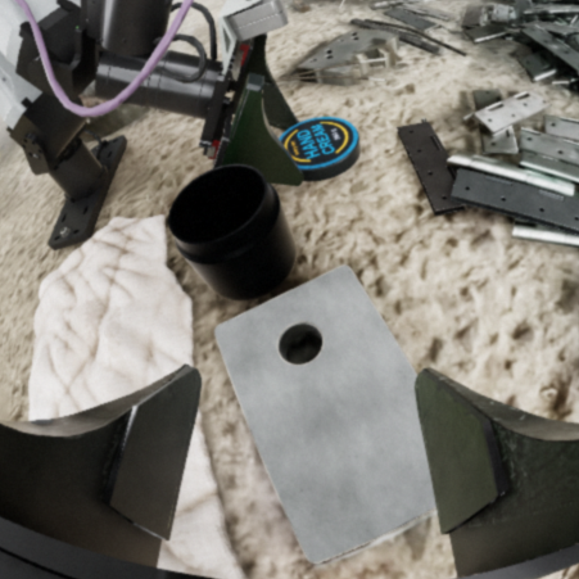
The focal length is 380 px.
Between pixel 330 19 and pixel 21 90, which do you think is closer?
pixel 21 90

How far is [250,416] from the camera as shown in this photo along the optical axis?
23.0 centimetres

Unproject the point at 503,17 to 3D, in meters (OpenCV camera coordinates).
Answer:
(0.347, -0.433, 0.425)

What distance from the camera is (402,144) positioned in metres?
0.348

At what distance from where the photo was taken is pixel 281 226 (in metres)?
0.262

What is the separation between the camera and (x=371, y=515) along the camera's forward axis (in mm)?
181

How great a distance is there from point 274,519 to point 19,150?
2.981 feet

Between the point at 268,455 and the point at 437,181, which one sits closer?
the point at 268,455

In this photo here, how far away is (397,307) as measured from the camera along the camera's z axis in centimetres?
26.4

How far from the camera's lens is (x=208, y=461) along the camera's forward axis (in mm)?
234

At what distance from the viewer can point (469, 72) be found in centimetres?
39.1

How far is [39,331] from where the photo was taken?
0.341 m

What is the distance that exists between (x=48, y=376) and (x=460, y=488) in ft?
1.077

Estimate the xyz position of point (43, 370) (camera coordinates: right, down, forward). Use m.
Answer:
(-0.225, 0.077, 0.290)

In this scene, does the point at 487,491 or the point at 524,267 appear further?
the point at 524,267

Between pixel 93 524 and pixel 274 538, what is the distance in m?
0.175

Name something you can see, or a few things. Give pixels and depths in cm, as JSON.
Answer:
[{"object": "black jar", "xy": [220, 217], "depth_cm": 31.6}, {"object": "grey metal block", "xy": [329, 483], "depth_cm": 19.7}, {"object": "loose hinge", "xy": [483, 166], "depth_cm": 29.2}, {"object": "dark steel hinge", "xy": [437, 177], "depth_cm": 30.4}]

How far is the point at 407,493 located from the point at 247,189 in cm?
24.6
